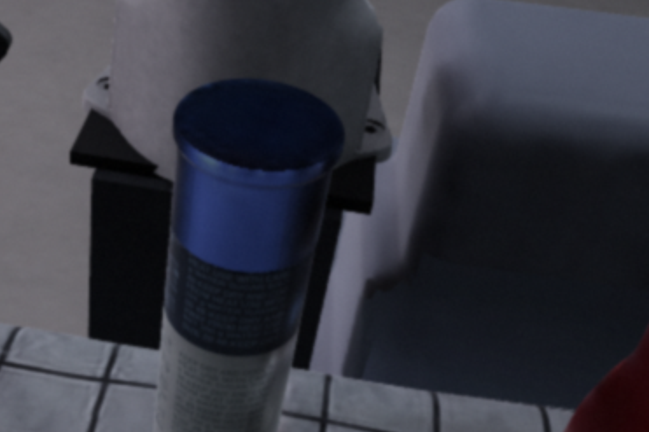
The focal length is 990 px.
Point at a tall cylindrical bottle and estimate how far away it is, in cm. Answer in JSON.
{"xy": [221, 410], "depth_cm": 33.1}
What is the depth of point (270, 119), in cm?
28.8
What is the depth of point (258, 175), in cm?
26.9
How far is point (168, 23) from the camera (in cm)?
51.6
